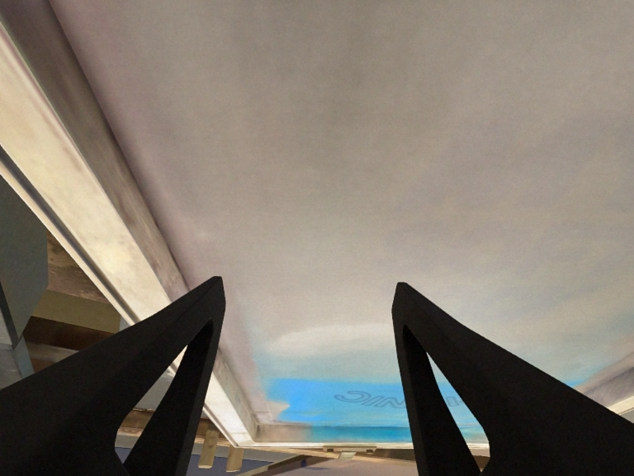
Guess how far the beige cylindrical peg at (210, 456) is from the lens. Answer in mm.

539mm

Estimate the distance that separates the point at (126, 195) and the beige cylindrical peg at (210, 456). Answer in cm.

55.1cm

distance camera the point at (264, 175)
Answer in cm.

15.6cm

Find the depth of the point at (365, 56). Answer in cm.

11.7cm

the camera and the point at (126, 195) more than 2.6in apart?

yes

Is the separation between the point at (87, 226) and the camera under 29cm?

yes

